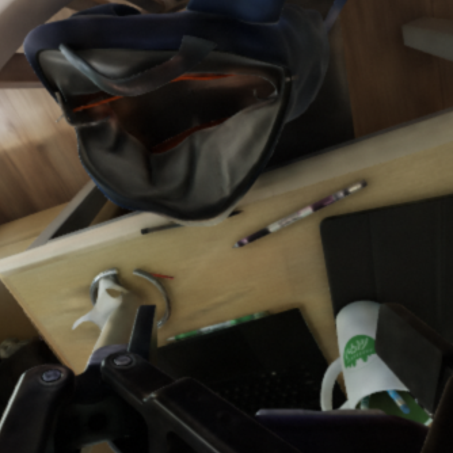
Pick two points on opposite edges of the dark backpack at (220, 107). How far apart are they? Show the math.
Real size ≈ 19.4 cm
Opposite edges: (188, 2), (246, 193)
Size in pixels = √((246 - 188)² + (193 - 2)²) = 200 px
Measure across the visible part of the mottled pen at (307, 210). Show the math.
Real size ≈ 18.2 cm
Opposite edges: (233, 248), (366, 181)
Size in pixels = √((366 - 233)² + (248 - 181)²) = 149 px
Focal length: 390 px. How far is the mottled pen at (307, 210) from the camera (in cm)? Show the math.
Depth = focal length · real size / size in pixels = 390 · 18.2 / 149 = 47.6 cm
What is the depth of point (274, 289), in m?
0.58
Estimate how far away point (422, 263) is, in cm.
49.6
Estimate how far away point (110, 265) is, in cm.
61.0
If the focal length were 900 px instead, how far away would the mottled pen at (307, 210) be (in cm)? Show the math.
Depth = focal length · real size / size in pixels = 900 · 18.2 / 149 = 109.9 cm
